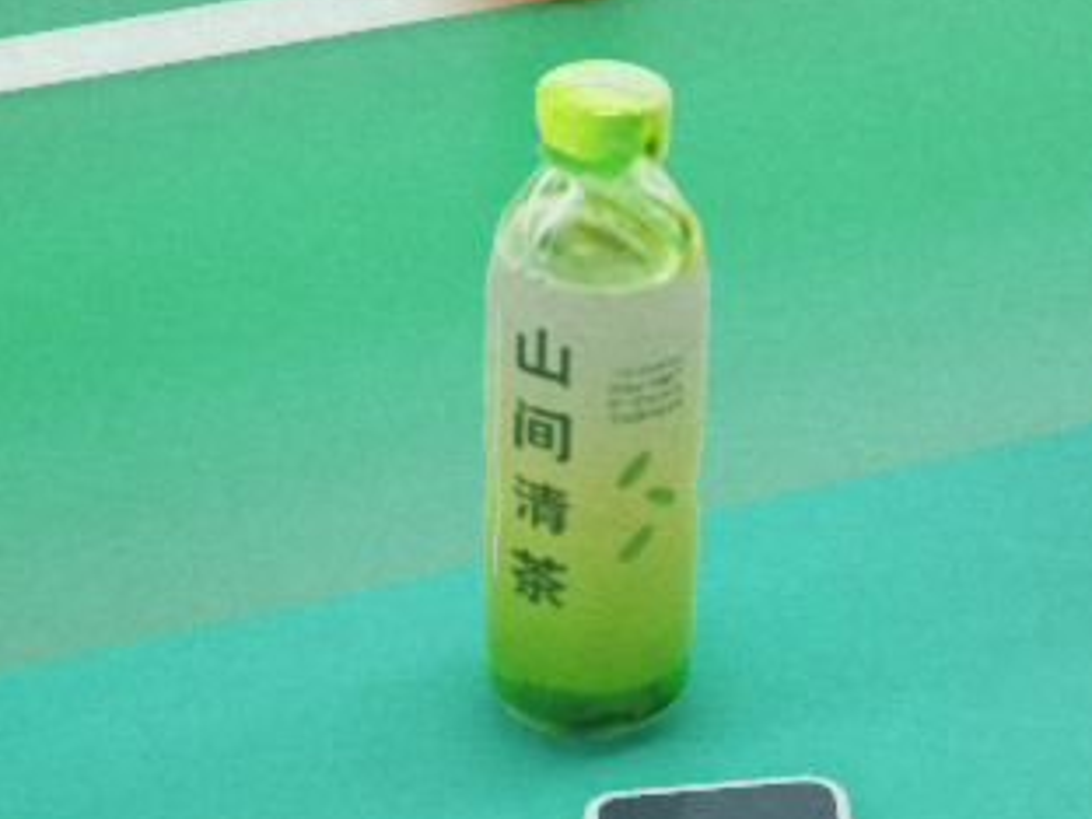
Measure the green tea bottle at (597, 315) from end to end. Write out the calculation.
True size ≈ 20.6 cm
Endpoints: (583, 738), (606, 59)
Apparent size = √((606 − 583)² + (738 − 59)²) = 679 px
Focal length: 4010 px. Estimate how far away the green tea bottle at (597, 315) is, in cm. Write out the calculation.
Depth = focal length × true size / apparent size = 4010 × 20.6 / 679 = 121.7 cm
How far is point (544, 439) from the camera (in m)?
1.141
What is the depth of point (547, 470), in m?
1.146
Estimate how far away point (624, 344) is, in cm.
112.4
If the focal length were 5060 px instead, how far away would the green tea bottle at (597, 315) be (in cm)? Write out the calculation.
Depth = focal length × true size / apparent size = 5060 × 20.6 / 679 = 153.5 cm
